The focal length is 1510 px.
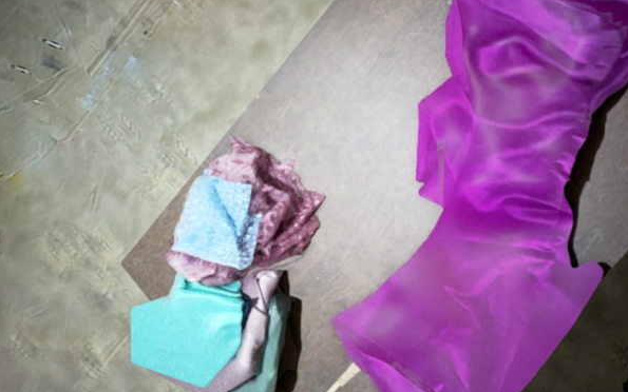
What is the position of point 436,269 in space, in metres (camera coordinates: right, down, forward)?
(0.267, 0.160, 3.299)

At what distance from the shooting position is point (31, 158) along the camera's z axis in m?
4.608

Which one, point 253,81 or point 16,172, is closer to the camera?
point 253,81

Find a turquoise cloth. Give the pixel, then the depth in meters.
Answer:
(179, 347), 3.376 meters

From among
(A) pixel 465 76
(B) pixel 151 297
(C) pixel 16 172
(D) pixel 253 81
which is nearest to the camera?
(A) pixel 465 76

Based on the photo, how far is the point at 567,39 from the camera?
310.6cm

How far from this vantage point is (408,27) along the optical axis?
3320mm

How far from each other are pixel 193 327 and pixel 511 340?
700 millimetres

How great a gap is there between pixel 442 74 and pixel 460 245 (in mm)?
374

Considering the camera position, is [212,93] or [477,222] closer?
[477,222]

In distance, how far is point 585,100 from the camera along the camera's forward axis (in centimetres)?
312.2

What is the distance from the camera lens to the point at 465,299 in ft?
10.745

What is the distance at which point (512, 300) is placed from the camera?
323.3 cm

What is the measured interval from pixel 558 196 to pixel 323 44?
25.20 inches

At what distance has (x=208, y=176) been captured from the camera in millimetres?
3368

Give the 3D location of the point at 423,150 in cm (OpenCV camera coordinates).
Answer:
(23.8, -10.0, 328.9)

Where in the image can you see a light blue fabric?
[229,227]

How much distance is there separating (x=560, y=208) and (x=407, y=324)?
0.430 metres

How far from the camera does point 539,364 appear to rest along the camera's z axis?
3.213 m
